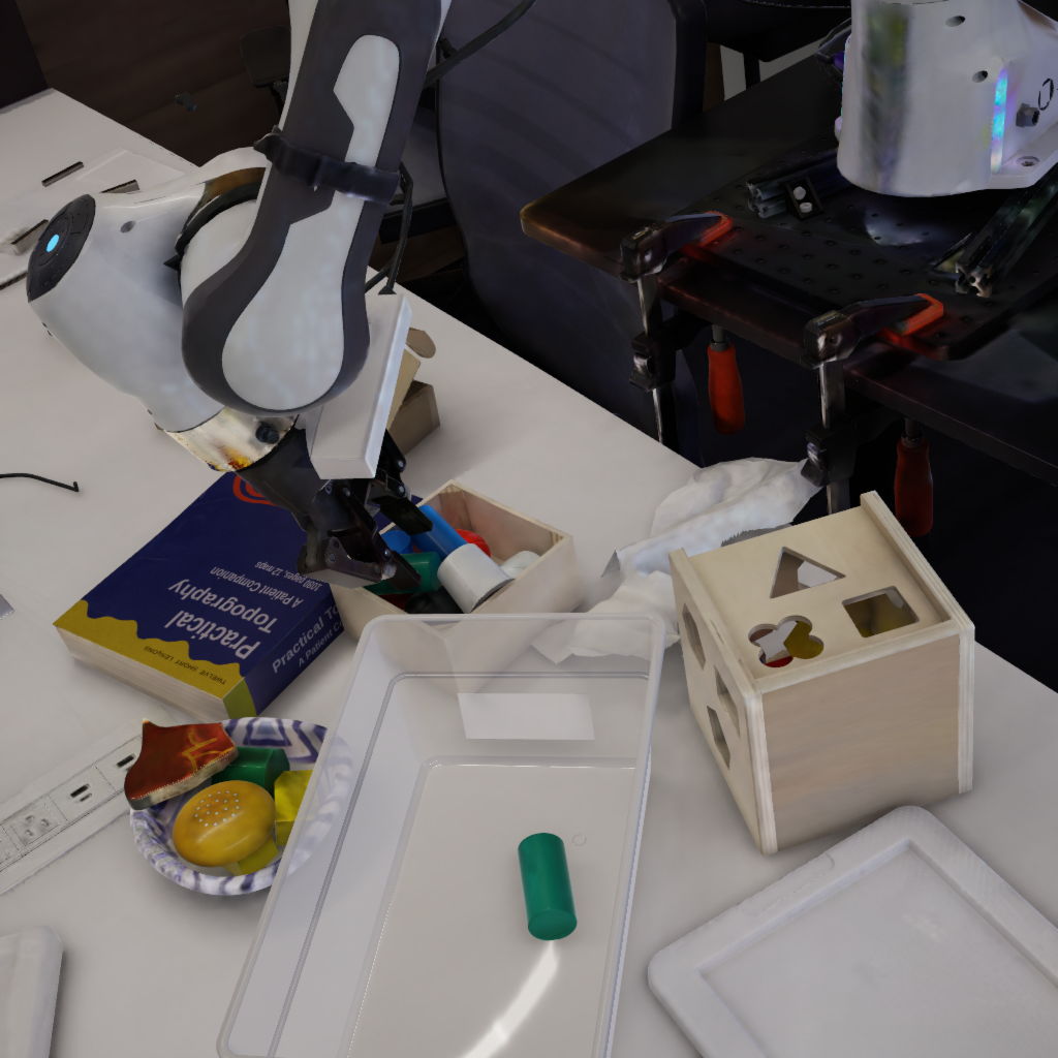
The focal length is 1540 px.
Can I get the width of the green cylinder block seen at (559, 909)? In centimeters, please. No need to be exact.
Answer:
It's about 3 cm across.
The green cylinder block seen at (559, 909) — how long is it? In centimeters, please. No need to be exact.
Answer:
Maybe 7 cm.
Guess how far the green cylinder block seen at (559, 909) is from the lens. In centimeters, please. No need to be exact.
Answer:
91 cm.
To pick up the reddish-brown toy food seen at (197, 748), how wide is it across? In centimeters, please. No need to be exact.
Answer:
Maybe 7 cm.
